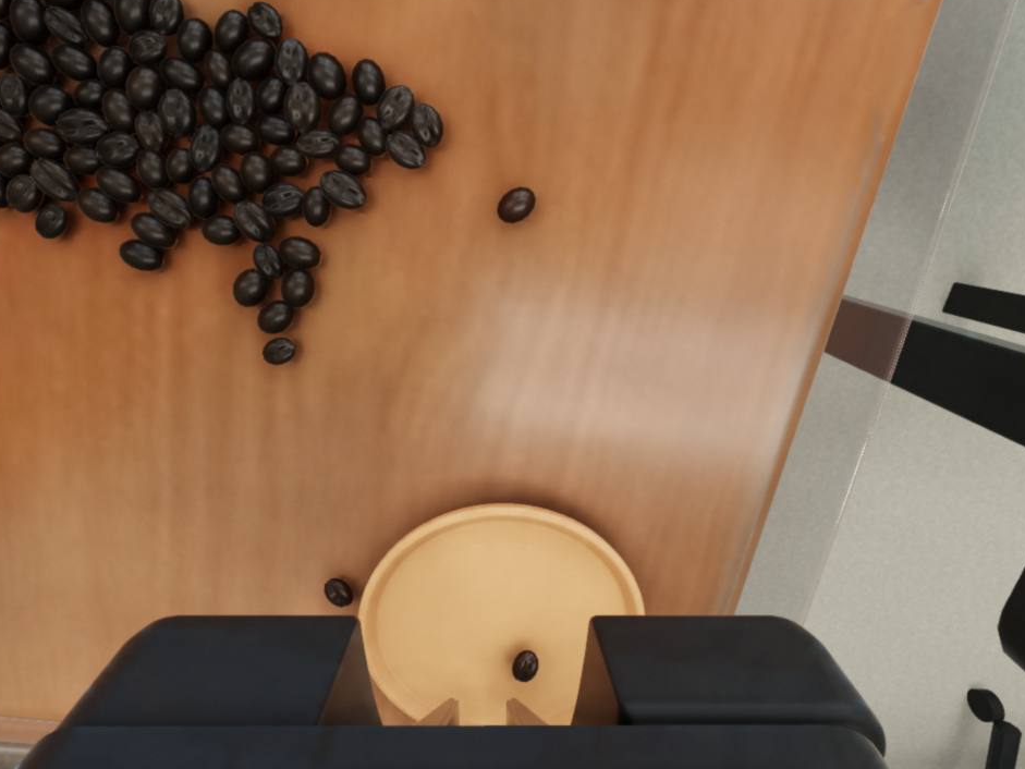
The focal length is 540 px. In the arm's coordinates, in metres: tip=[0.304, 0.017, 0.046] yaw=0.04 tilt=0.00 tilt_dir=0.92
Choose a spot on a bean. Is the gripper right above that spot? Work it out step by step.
Bean: pixel (151, 258)
Spot straight below the gripper: (483, 661)
Offset right in the image ≈ -0.078 m
Offset up in the image ≈ 0.114 m
Image right, in the arm's axes = (cos(yaw), sin(yaw)) = (cos(0.04), sin(0.04)) = (0.999, 0.040)
Image up, in the arm's axes = (-sin(yaw), cos(yaw)) = (-0.040, 0.999)
Move = offset right × image right + offset up × image up = -0.078 × (0.999, 0.040) + 0.114 × (-0.040, 0.999) = (-0.082, 0.111) m
New position = tip + move = (0.304, 0.017) + (-0.082, 0.111) = (0.222, 0.128) m
Distance to move = √((-0.082)² + 0.111²) = 0.138 m
Lined up (within 0.02 m)? 0.138 ≥ 0.02, so no
